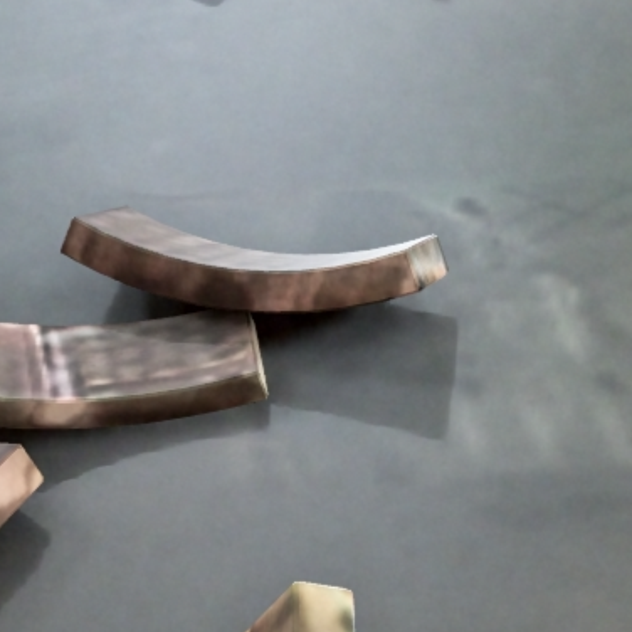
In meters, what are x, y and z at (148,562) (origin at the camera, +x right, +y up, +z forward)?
(-0.024, -0.035, 0.169)

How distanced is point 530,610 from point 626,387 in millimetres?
46

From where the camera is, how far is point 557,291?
8.11 inches

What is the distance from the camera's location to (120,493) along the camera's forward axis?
7.10 inches

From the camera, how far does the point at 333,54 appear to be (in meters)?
0.286

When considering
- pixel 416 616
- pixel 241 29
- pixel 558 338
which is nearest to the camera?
pixel 416 616

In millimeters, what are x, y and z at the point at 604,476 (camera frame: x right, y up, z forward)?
(42, -23, 171)

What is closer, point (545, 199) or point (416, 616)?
point (416, 616)

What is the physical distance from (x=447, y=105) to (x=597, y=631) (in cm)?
14.0

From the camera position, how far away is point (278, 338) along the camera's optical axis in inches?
8.07

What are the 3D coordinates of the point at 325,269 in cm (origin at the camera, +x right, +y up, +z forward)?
(0.1, 0.7, 19.2)

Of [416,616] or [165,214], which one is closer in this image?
[416,616]

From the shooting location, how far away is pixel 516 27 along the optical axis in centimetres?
28.6

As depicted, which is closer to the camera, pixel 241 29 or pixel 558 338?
pixel 558 338

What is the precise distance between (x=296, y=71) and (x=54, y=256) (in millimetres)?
81

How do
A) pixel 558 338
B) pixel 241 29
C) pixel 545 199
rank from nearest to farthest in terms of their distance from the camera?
pixel 558 338
pixel 545 199
pixel 241 29

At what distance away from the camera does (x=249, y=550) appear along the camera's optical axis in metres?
0.168

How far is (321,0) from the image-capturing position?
310mm

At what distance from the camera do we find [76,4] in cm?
32.6

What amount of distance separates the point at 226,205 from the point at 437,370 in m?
0.067

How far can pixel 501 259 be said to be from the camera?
0.215 meters

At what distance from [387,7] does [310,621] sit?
212 millimetres

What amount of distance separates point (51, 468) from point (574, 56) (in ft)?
0.506
